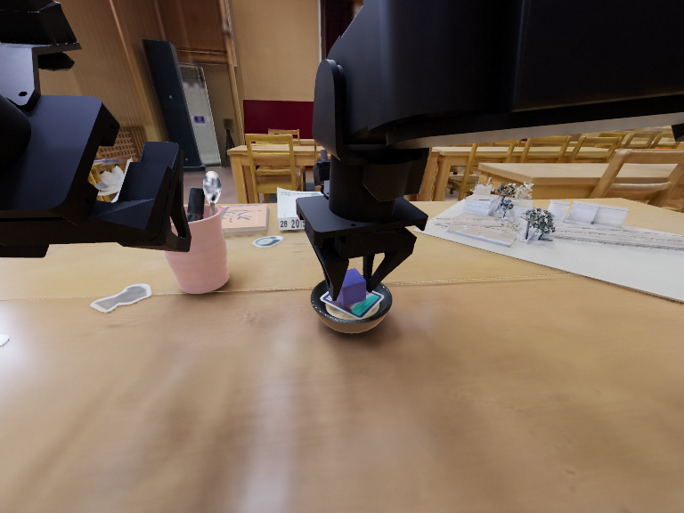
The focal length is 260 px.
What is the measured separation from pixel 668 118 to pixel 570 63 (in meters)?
0.060

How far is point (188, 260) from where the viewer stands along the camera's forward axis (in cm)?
31.8

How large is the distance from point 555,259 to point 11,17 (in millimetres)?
632

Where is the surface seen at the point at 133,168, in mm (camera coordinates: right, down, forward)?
(-112, -47, 139)

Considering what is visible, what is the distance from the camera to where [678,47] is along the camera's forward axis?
92mm

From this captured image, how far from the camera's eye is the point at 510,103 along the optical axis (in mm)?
106

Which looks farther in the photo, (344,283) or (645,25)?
(344,283)

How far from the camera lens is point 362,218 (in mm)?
200

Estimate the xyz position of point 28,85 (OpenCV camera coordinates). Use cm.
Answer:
(-14.7, -8.1, 12.1)

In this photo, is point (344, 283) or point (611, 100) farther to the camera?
point (344, 283)

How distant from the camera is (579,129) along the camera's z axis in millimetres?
128

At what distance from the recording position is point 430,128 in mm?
117

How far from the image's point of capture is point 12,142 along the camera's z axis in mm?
107

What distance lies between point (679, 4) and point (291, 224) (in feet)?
1.669

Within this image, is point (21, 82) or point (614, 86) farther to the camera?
point (21, 82)

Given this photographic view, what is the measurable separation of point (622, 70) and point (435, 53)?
0.068m

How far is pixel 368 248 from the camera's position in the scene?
212 millimetres
